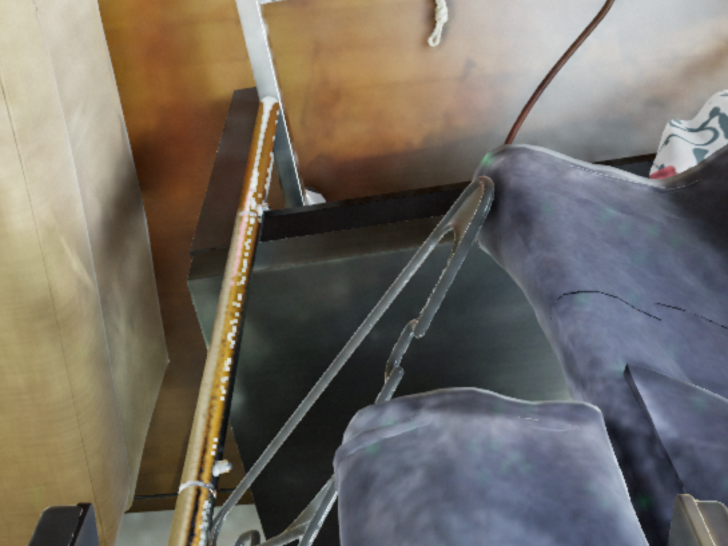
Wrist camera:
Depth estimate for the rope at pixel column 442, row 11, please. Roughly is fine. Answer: 122 centimeters
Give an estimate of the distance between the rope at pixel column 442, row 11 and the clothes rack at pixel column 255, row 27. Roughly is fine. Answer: 24 centimeters
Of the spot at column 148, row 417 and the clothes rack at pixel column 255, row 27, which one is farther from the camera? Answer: the spot at column 148, row 417
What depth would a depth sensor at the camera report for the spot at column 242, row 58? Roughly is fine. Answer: 126 centimeters
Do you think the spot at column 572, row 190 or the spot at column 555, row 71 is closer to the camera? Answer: the spot at column 572, row 190
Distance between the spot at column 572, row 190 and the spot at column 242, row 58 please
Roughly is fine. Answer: 75 centimeters
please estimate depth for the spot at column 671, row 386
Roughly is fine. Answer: 42 centimeters
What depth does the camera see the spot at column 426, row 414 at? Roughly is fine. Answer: 40 centimeters
